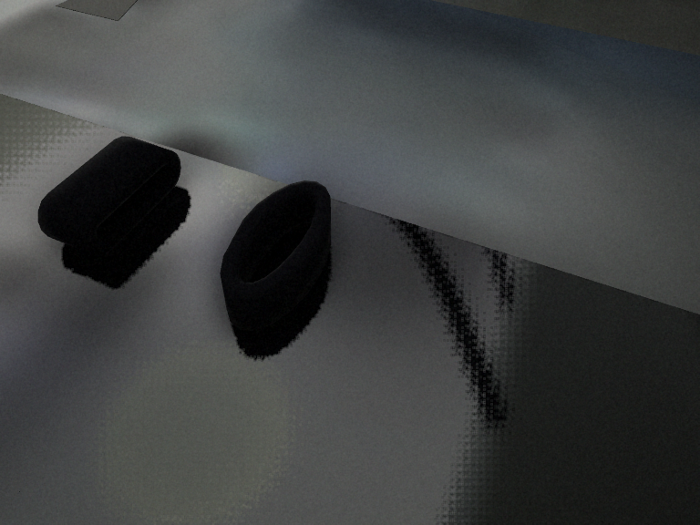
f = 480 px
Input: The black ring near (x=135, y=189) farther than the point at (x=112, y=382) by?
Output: 2.4 centimetres.
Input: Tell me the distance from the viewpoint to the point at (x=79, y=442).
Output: 9.4 centimetres.
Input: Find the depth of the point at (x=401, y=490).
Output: 9.0 centimetres.
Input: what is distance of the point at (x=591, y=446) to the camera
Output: 9.7 centimetres.
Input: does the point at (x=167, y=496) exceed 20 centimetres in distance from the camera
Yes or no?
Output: No.
